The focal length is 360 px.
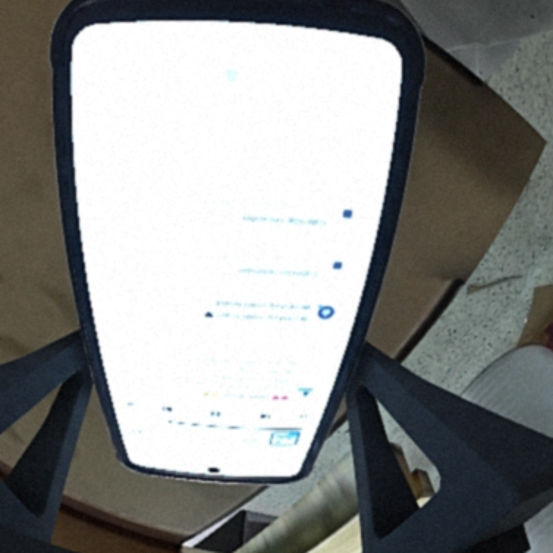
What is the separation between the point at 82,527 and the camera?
0.258 m

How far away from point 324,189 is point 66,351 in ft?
0.255

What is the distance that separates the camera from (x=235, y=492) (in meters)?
0.242

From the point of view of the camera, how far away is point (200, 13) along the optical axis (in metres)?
0.053

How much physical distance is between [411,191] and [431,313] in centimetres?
6.8

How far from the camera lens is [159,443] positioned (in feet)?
0.397

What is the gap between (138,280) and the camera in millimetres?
83

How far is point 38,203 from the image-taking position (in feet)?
0.470

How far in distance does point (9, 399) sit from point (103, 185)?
52 millimetres

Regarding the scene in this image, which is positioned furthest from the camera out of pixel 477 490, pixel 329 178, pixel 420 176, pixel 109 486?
pixel 109 486

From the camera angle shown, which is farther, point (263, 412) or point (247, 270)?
point (263, 412)

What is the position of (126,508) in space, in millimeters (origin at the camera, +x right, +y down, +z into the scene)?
(-123, 219, 261)

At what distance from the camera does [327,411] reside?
115mm

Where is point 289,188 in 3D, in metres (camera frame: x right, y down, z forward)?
(0.003, -0.018, 0.073)

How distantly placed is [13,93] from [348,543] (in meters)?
0.334

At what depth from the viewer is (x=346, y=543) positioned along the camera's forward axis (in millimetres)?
200

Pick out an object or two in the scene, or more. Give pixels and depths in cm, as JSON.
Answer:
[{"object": "brown scrap", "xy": [547, 302], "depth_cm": 140.9}, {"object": "smartphone", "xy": [275, 276], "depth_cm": 8.4}]

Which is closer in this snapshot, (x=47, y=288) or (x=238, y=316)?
(x=238, y=316)
